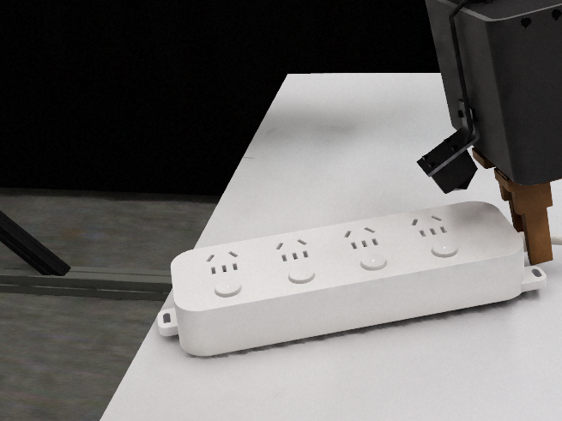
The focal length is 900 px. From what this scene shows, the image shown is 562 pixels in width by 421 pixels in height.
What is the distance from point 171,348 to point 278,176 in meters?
0.227

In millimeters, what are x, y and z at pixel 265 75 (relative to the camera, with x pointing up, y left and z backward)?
(305, 35, -2040)

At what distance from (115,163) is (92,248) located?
25.7 centimetres

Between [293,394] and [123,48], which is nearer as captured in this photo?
[293,394]

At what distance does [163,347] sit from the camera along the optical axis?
0.517m

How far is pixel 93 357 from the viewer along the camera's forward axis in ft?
5.650

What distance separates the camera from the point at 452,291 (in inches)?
20.06

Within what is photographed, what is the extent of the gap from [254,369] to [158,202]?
1.827 m

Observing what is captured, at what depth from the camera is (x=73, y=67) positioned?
2169 mm

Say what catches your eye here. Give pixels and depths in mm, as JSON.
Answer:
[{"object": "white power strip", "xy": [486, 261], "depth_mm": 505}]

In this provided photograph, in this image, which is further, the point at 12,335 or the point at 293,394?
the point at 12,335

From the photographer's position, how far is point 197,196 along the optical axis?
2.302m

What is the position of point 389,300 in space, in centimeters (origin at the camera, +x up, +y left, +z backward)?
(-5.1, -6.1, -50.6)

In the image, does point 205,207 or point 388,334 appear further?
point 205,207

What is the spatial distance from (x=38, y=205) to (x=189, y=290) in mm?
1924

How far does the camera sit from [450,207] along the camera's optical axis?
558 mm

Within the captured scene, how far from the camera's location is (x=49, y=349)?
69.33 inches

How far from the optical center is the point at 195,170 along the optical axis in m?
2.211
